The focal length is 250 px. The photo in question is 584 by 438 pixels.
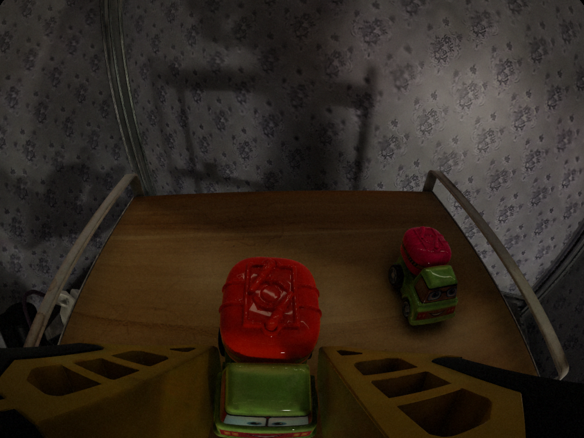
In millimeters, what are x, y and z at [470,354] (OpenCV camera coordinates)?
(99, 75, 99)

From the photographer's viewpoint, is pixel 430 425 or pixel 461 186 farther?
pixel 461 186

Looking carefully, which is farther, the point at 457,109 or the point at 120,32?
the point at 120,32

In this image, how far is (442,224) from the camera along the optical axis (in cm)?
18.3

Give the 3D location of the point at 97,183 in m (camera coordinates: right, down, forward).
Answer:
(-0.527, -0.095, 0.527)

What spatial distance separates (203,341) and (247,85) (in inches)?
17.77

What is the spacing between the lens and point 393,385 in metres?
0.034

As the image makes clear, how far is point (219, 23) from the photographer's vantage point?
1.170 ft

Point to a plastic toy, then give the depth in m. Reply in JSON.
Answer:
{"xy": [263, 290], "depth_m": 0.058}

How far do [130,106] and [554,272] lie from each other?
1.211 metres

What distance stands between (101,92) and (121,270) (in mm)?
605

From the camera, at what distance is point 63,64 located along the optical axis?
313 mm

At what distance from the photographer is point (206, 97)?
470 millimetres

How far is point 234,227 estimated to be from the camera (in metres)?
0.175

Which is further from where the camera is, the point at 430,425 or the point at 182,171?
the point at 182,171

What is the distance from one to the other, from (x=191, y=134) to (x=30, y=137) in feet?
1.328

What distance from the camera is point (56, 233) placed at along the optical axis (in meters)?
0.425

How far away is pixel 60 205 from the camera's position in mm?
424
